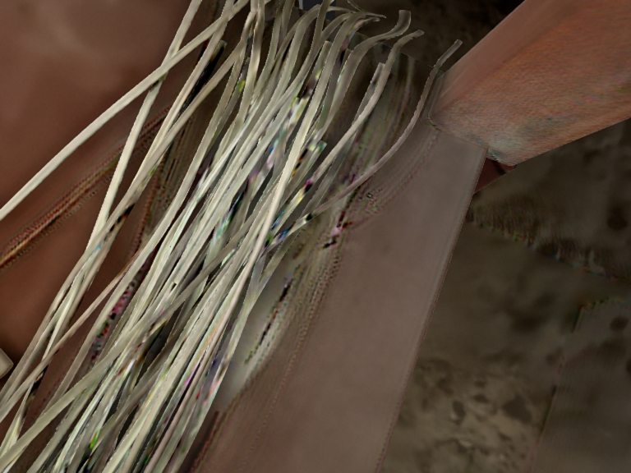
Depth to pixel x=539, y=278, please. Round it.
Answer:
27 in
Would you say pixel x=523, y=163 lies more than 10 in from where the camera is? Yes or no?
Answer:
Yes
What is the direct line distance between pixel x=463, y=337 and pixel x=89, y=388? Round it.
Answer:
23 in
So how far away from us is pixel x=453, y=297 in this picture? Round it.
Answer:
27 in
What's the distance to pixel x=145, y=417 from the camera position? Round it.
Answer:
8 in
